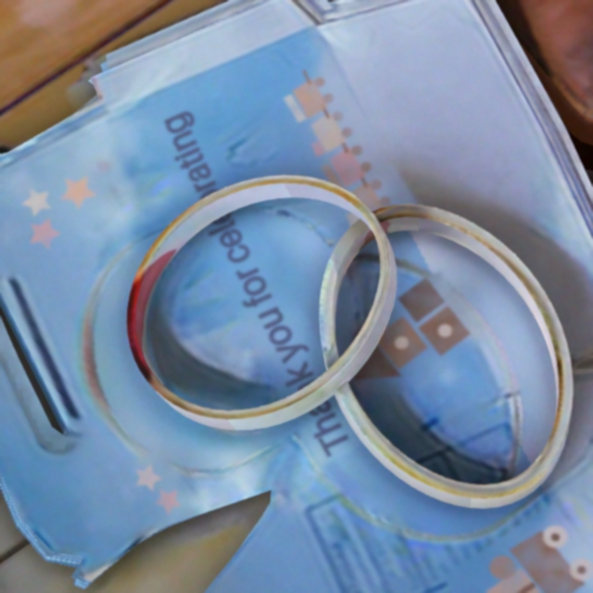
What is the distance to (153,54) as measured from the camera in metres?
0.742

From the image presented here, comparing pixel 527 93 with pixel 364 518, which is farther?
pixel 527 93

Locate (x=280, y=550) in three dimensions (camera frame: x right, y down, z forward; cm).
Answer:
(-0.5, 7.8, 68.0)

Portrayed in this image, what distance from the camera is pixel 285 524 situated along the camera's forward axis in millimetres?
683

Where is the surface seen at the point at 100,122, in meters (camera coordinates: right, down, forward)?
(-0.065, -0.058, 0.735)

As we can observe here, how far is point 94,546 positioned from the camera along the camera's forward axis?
2.230ft

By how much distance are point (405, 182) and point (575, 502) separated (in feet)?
0.394

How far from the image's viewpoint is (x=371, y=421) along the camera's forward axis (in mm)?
695

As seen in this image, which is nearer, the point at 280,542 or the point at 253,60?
the point at 280,542

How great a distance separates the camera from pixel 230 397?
70.0cm

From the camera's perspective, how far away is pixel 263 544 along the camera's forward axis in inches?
26.80

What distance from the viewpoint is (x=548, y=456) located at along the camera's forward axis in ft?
2.212

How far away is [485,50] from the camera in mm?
734

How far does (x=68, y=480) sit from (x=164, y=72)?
0.472ft

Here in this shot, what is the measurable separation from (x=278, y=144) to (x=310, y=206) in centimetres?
2.5

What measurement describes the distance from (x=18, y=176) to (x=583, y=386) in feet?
0.645
